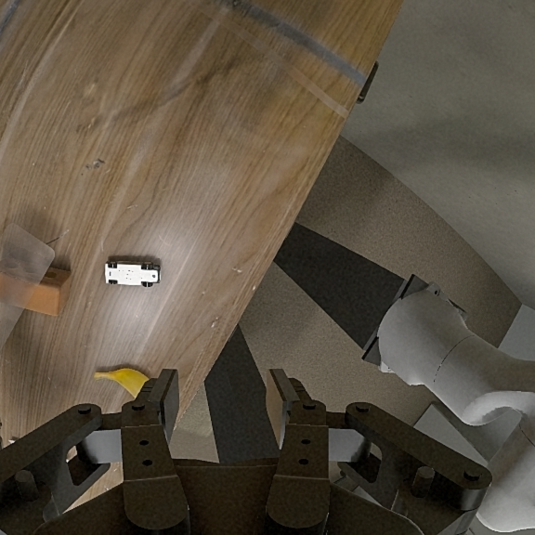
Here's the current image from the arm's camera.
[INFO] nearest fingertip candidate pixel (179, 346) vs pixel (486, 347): Pixel (179, 346).
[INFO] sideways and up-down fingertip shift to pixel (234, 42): 1.6 cm right, 32.4 cm up.
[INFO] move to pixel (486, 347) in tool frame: 35.8 cm right, 6.4 cm down, 18.1 cm forward.
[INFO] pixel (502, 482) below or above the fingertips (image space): Below.
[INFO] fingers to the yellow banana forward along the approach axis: 27.8 cm.
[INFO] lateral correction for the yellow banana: Left.
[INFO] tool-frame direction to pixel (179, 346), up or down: Down.
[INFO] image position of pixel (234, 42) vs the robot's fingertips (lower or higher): Higher.
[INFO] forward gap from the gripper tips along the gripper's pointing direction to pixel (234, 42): 21.6 cm.
